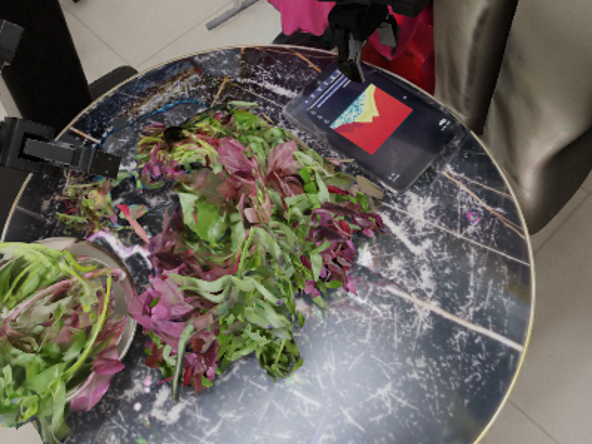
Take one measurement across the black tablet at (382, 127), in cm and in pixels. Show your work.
Physical size ~ 24.5 cm
Edge pixels: (313, 79), (432, 161)
Size in pixels = sqrt((432 - 313)**2 + (161 - 79)**2) = 145 px
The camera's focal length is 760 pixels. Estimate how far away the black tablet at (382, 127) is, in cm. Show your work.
Distance = focal length * physical size / size in pixels = 760 * 24.5 / 145 = 128.4 cm
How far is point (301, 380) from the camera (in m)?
1.01
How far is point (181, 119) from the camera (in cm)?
123.8
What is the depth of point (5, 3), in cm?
126.4
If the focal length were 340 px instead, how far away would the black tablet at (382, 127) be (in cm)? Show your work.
Distance = focal length * physical size / size in pixels = 340 * 24.5 / 145 = 57.4 cm
